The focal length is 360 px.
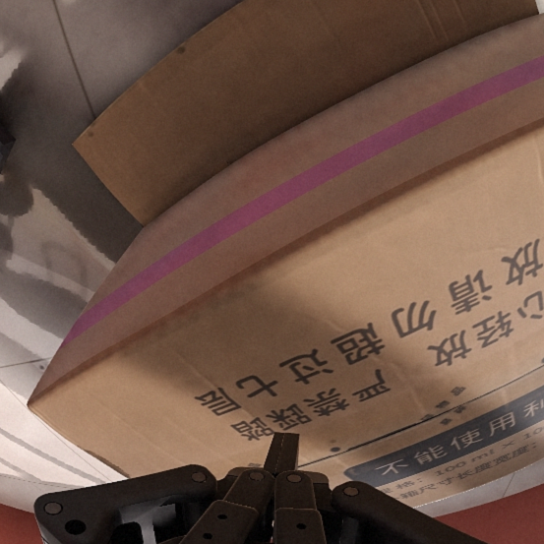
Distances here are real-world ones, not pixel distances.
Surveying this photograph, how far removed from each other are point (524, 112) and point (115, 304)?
24.8cm

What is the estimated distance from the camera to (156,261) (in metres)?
0.242

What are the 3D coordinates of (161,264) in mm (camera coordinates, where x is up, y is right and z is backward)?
(5, -71, -227)

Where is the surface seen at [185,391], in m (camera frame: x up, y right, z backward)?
(-0.060, -0.045, -0.174)

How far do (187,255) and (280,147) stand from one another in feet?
0.493

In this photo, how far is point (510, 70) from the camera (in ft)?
0.496

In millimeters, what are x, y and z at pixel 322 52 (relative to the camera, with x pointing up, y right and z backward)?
(212, 43, -303)

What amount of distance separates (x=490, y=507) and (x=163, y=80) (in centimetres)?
147.5

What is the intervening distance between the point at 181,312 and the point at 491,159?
0.131 m

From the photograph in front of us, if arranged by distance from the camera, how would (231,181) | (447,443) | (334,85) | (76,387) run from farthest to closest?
(334,85) > (231,181) > (447,443) > (76,387)

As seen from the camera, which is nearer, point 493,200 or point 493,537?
point 493,200

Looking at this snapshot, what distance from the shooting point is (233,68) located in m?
0.313

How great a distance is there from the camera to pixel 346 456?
0.208m

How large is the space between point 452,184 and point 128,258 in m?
0.293

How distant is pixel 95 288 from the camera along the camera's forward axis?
0.496m

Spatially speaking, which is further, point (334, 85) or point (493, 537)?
point (493, 537)

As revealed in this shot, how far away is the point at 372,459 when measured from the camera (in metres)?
0.211

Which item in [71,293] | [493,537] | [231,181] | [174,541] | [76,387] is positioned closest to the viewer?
[174,541]

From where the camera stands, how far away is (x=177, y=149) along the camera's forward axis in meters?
0.362

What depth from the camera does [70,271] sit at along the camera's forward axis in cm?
48.2

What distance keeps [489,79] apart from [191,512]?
0.801 feet

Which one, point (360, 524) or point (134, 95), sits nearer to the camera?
point (360, 524)

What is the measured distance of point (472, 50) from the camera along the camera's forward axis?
23.5 cm
